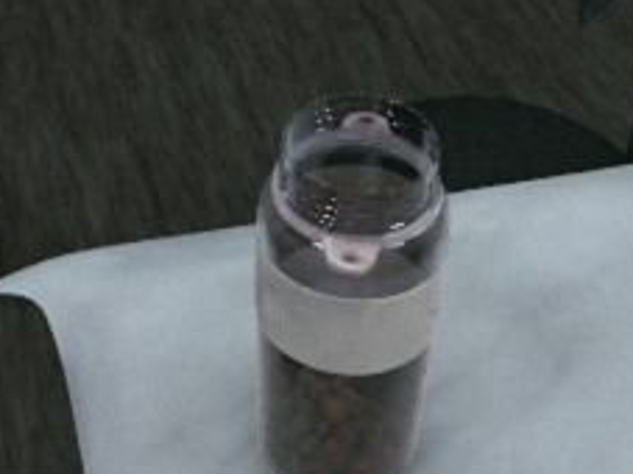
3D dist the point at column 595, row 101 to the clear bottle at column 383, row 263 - 1.61 meters.
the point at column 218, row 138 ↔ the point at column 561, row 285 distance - 1.25 meters.
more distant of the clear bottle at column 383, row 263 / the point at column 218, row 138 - The point at column 218, row 138.
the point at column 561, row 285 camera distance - 0.71 meters.
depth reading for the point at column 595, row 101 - 2.02 meters.
